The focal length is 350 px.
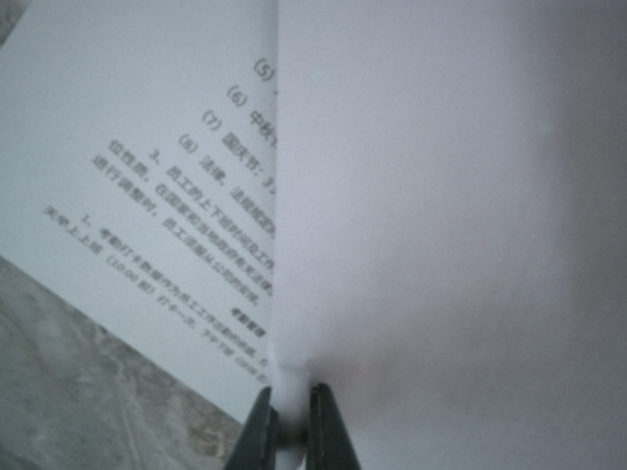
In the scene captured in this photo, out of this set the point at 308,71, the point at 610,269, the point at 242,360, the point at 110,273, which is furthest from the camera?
the point at 242,360

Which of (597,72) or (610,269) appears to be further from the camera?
(610,269)

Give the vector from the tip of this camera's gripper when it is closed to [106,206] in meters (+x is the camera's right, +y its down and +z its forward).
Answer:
(-0.058, -0.055, 0.011)

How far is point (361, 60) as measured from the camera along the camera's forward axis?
0.069 m

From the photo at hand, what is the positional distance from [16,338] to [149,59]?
0.419 feet

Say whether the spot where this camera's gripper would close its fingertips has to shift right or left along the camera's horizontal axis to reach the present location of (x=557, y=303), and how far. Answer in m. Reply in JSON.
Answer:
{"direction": "right", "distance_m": 0.077}

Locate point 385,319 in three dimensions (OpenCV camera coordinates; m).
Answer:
(0.020, 0.023, 0.098)

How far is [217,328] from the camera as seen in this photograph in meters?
0.132

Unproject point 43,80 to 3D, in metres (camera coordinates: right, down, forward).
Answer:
(-0.071, -0.041, 0.090)

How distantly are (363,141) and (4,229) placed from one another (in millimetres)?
119

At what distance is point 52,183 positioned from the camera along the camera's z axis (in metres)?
0.104

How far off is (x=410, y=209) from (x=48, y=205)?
10.9cm

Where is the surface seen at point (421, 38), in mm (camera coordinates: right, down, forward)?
(21, -38, 67)

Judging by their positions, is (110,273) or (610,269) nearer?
(610,269)

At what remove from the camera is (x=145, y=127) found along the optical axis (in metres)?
0.096

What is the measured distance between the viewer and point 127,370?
147 mm

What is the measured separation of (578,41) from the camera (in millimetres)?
70

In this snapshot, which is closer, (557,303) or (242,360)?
(557,303)

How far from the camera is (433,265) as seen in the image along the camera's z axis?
0.093 m

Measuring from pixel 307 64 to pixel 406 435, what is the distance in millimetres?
128

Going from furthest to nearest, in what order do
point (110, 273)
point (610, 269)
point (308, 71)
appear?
point (110, 273) → point (610, 269) → point (308, 71)

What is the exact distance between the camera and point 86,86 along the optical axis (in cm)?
9.1

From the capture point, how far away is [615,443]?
14.1cm

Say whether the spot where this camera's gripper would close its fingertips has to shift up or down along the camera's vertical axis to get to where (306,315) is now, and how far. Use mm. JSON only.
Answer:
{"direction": "up", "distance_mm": 26}

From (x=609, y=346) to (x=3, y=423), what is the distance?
0.840ft

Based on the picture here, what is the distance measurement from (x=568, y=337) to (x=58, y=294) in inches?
6.78

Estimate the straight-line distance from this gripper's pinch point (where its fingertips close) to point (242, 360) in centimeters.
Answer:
4.9
